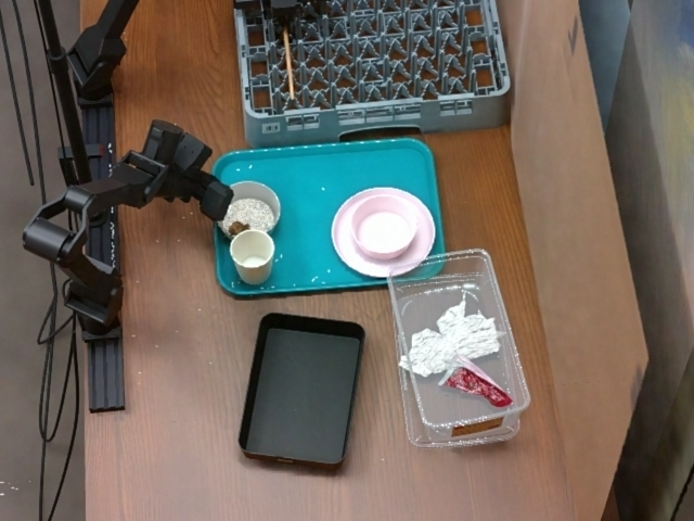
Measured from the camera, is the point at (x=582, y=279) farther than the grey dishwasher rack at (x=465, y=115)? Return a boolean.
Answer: False
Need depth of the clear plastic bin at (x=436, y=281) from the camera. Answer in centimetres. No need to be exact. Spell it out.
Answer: Three hundred five centimetres.
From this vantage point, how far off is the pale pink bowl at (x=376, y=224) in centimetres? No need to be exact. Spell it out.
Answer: Three hundred fourteen centimetres.
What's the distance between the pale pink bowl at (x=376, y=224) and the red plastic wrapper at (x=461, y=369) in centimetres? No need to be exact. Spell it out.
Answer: Thirty-three centimetres.
